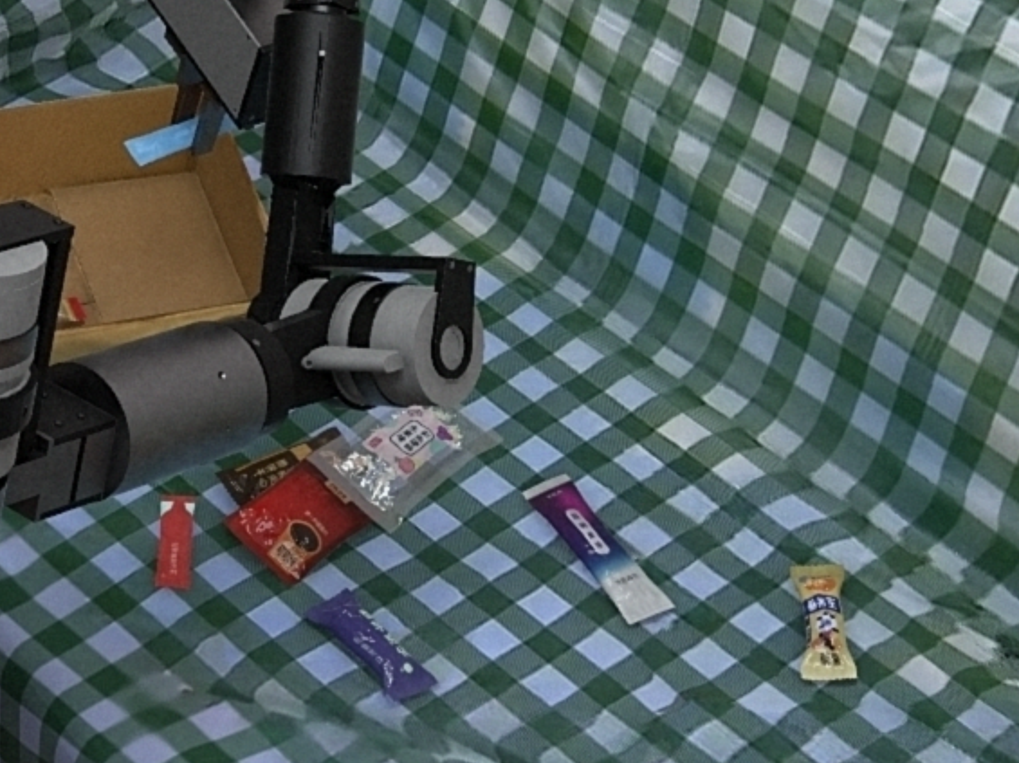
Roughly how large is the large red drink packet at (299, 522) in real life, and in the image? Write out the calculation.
Physical span ≈ 6.9 cm
Edges: (270, 487), (326, 555)
Span in the image = sqrt((326 - 270)^2 + (555 - 487)^2) = 88 px
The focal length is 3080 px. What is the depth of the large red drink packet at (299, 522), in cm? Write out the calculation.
Distance = focal length * physical span / span in the image = 3080 * 6.9 / 88 = 241.5 cm
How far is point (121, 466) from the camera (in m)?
1.80
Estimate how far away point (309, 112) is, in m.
2.05
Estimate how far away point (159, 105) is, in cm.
254.9
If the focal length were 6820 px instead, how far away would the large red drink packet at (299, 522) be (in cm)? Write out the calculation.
Distance = focal length * physical span / span in the image = 6820 * 6.9 / 88 = 534.8 cm
